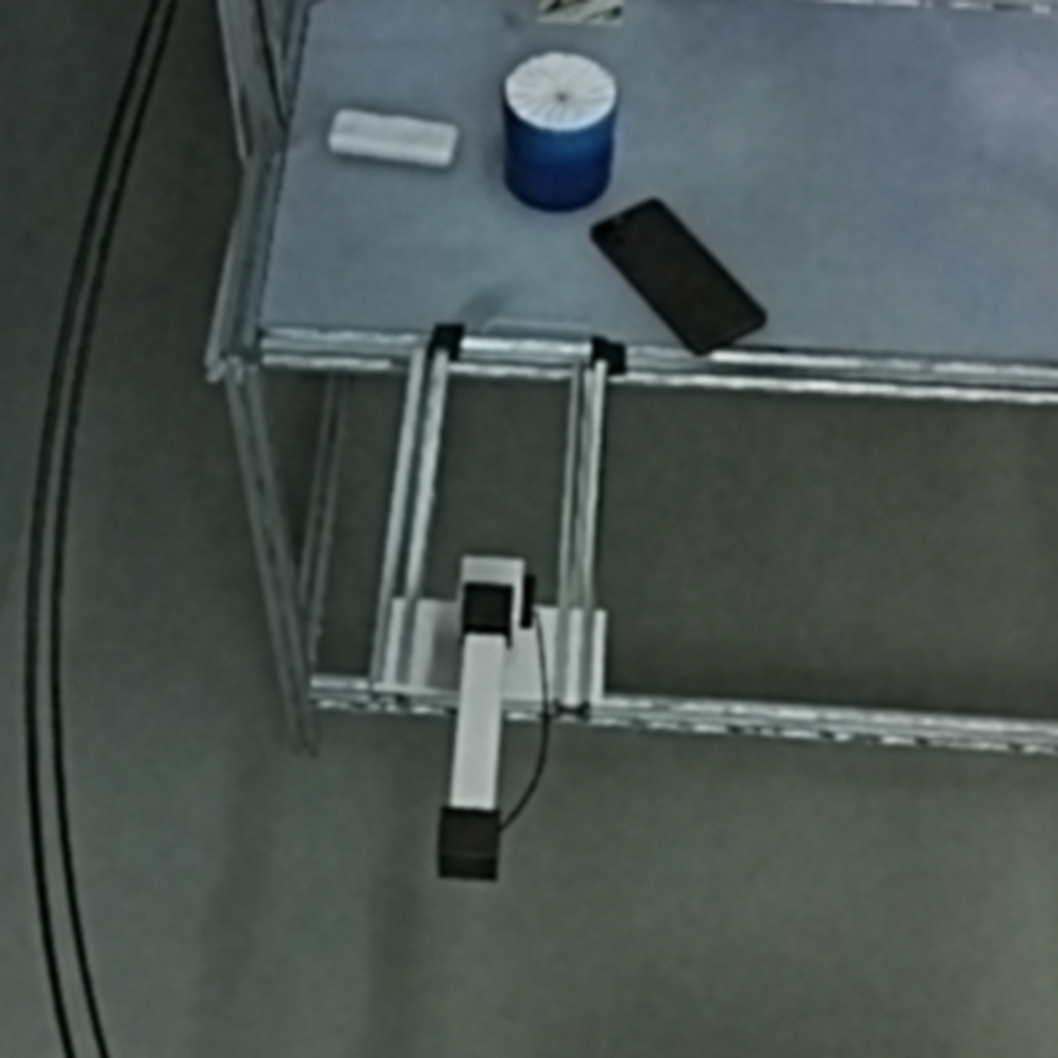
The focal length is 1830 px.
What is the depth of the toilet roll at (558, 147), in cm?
158.7
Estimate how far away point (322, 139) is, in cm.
170.2
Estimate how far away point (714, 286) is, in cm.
158.5
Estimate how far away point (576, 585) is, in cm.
141.9
